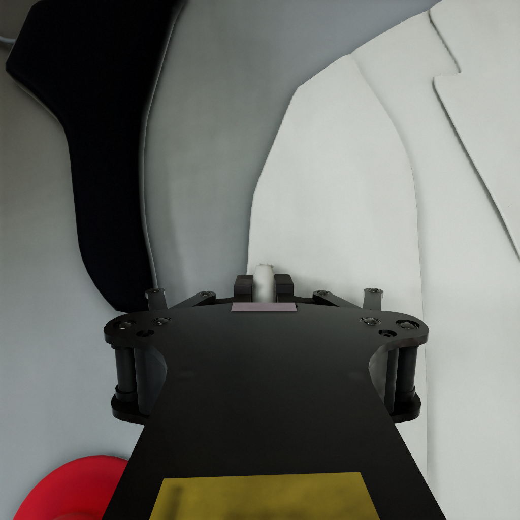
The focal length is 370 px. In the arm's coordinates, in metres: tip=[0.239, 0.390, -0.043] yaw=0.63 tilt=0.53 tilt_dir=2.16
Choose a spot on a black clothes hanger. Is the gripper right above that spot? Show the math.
Black clothes hanger: pixel (103, 118)
Spot straight below the gripper: (262, 298)
Offset right in the picture: about -0.086 m
Offset up in the picture: about 0.095 m
Picture right, in the arm's axes = (cos(yaw), sin(yaw)) = (cos(0.63), sin(0.63)) = (0.808, 0.589)
Picture up, in the arm's axes = (-sin(yaw), cos(yaw)) = (-0.589, 0.808)
Move = offset right * picture right + offset up * picture up = -0.086 * (0.808, 0.589) + 0.095 * (-0.589, 0.808) = (-0.125, 0.026) m
New position = tip + move = (0.239, 0.390) + (-0.125, 0.026) = (0.114, 0.416) m
Length of the move = sqrt((-0.125)^2 + 0.026^2) = 0.128 m
Lined up (within 0.02 m)? 0.128 >= 0.02, so no
